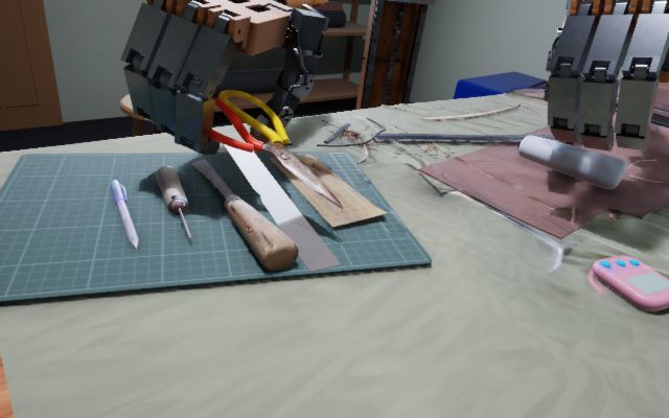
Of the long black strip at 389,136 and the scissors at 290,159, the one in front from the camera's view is the scissors.
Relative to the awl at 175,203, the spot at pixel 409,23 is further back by 0.736 m.
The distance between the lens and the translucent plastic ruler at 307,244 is 0.514 m.
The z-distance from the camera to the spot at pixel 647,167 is 0.875 m.
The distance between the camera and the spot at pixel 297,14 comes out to 0.556 m.
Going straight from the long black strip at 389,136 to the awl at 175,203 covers 0.425 m.
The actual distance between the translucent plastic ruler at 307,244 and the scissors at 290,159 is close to 0.097 m.
